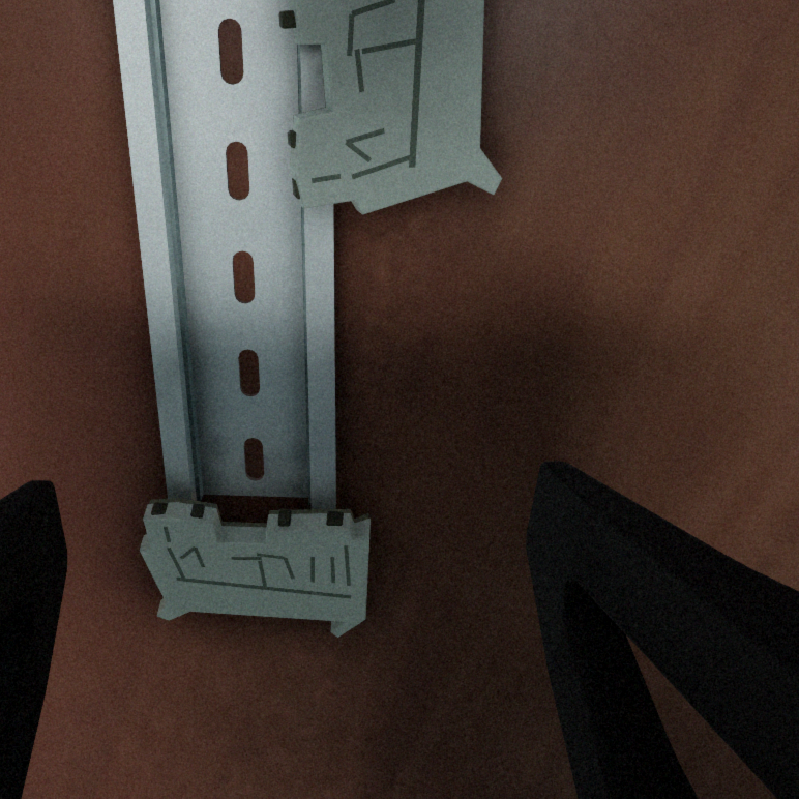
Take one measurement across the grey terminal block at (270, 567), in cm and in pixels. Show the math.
Physical span ≈ 4.6 cm
Edges: (145, 560), (367, 574)
Span in the image = √((367 − 145)² + (574 − 560)²) = 222 px
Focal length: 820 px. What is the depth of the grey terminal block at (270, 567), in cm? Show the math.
Depth = focal length × physical span ÷ span in the image = 820 × 4.6 ÷ 222 = 17.0 cm
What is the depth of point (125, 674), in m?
0.20
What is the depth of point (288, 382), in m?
0.16
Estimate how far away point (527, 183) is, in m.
0.14
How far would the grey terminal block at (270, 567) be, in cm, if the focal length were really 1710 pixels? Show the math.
Depth = focal length × physical span ÷ span in the image = 1710 × 4.6 ÷ 222 = 35.4 cm
